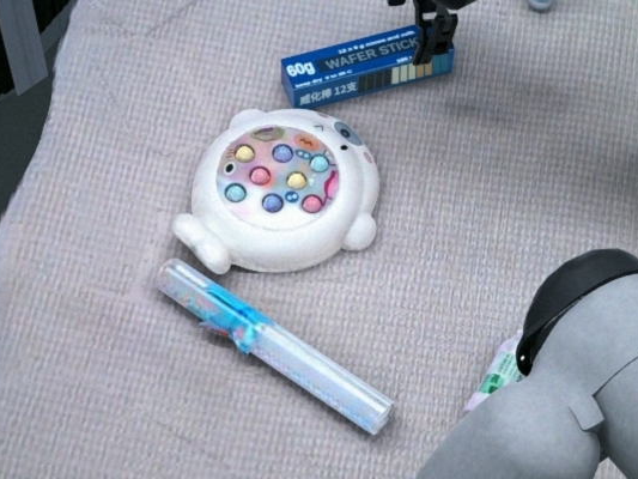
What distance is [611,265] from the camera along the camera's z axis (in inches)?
49.40

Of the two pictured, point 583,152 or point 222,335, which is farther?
point 583,152

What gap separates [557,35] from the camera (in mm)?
2178

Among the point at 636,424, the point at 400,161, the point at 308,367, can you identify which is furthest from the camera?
the point at 400,161

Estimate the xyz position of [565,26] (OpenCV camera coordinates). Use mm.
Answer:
(310, -267, 2185)

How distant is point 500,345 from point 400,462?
0.567 feet

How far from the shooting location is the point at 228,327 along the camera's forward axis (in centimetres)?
193.4

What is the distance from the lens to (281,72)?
211.3 cm

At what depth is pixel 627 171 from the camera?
6.820 ft

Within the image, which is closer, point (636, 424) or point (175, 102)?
point (636, 424)

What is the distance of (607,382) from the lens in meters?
1.215

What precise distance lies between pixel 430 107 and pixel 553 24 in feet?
0.665

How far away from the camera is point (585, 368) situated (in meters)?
1.225

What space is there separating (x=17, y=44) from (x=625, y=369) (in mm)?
1886

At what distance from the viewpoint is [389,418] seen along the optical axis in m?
1.917

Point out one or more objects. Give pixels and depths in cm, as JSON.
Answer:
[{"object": "clear tube", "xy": [177, 273], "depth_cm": 195.7}, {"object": "white toy", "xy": [244, 207], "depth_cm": 199.4}]

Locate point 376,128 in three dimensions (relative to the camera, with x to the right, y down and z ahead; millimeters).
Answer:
(70, -134, 2107)

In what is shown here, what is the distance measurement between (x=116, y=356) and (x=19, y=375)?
0.109 m
